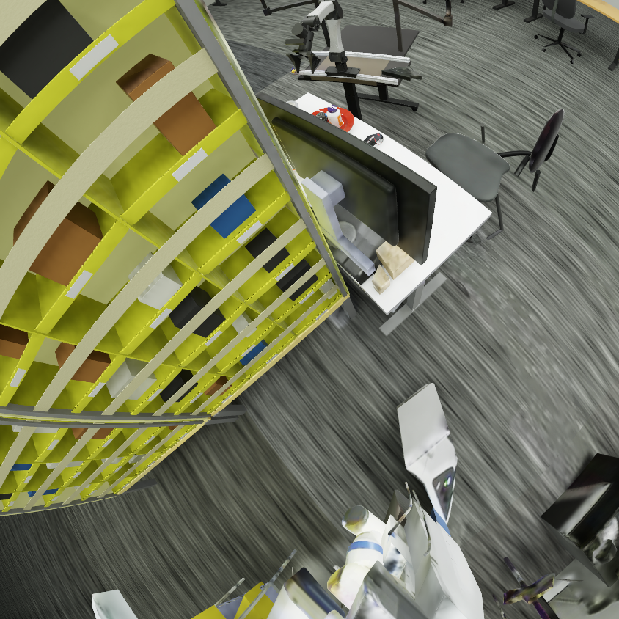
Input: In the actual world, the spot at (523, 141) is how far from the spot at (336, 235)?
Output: 7 feet
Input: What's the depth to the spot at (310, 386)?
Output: 6 feet
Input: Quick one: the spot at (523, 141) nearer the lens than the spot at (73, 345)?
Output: nope
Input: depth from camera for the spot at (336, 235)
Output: 3 feet
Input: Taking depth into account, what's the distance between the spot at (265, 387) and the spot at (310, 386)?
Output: 1 foot
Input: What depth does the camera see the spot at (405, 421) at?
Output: 4 feet
